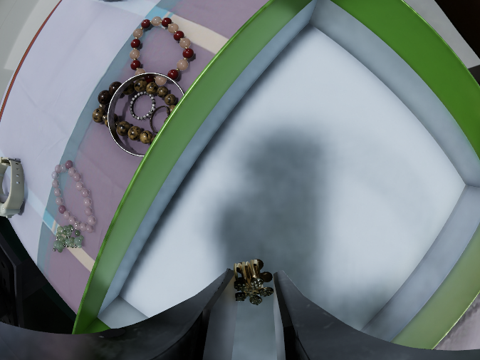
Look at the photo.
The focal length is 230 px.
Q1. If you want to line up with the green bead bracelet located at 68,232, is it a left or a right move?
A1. left

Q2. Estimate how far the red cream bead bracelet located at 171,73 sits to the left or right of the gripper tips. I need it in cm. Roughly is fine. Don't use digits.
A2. six centimetres left

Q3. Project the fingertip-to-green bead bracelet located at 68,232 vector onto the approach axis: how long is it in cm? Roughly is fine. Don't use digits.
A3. three centimetres

